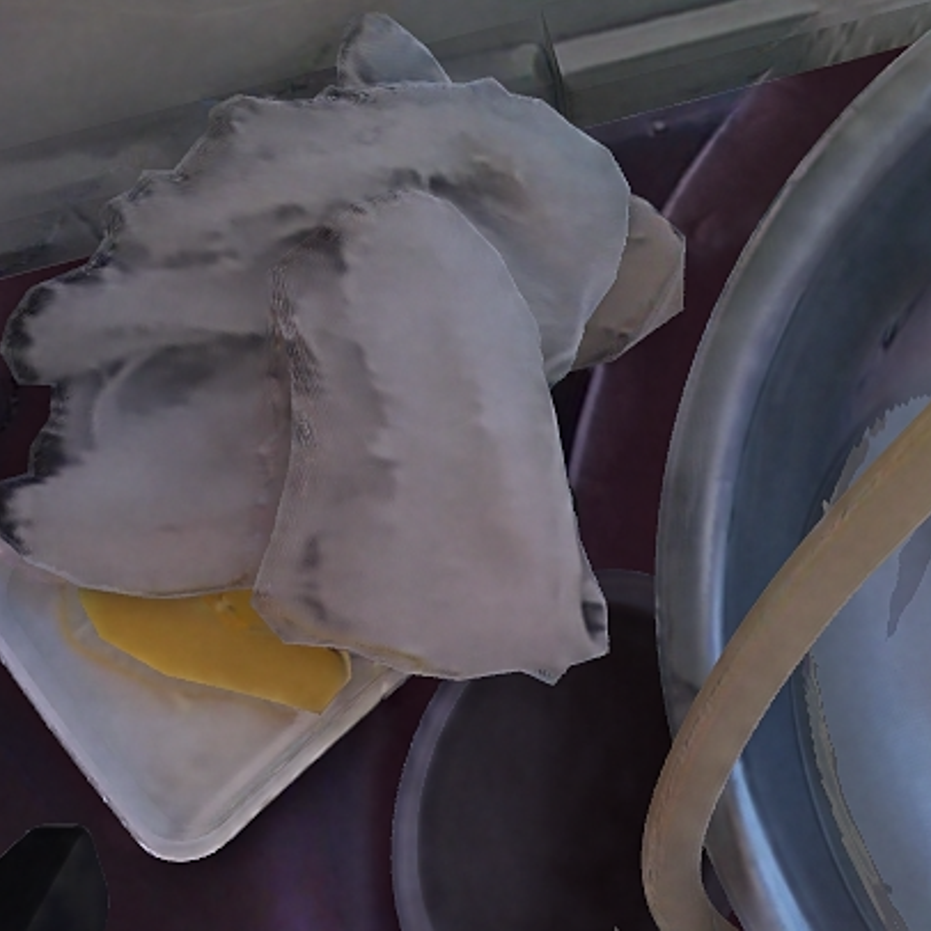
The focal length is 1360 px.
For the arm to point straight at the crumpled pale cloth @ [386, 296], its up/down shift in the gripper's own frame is 75 mm down.
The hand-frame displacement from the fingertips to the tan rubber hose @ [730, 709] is 30 mm right, 133 mm down and 151 mm forward.
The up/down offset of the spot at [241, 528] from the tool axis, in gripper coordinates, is 137 mm down.
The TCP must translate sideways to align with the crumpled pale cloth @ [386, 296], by 57 mm left.
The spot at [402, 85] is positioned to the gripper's left.
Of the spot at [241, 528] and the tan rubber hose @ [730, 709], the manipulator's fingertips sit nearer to the tan rubber hose @ [730, 709].
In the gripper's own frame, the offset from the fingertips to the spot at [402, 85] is 58 mm left, 38 mm down and 300 mm forward.
